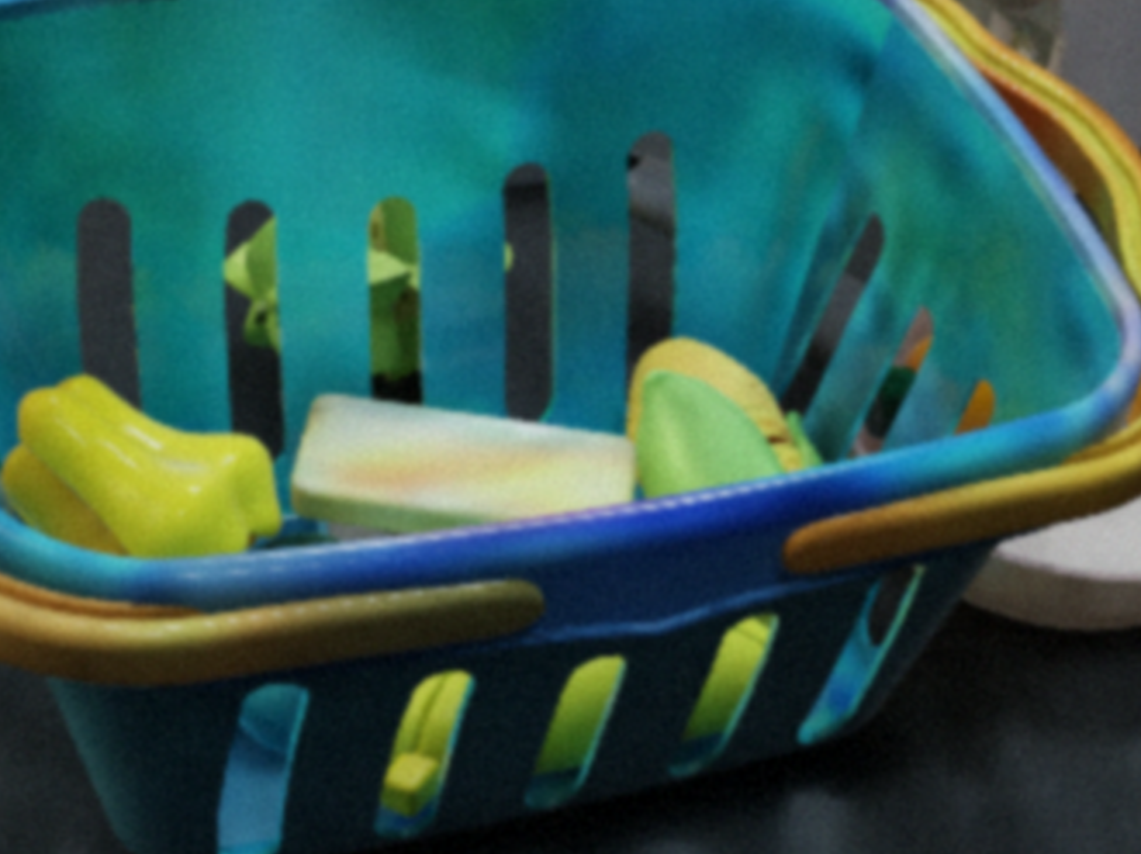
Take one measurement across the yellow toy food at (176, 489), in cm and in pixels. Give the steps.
Physical size ≈ 5.7 cm
Edge pixels: (18, 430), (280, 529)
Size in pixels = √((280 − 18)² + (529 − 430)²) = 280 px
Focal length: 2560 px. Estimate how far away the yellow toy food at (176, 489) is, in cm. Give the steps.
Depth = focal length × physical size / size in pixels = 2560 × 5.7 / 280 = 52.1 cm
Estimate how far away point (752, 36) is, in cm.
60.2
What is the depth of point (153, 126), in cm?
55.3
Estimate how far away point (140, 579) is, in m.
0.42
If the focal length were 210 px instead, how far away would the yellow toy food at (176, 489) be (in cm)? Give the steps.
Depth = focal length × physical size / size in pixels = 210 × 5.7 / 280 = 4.3 cm
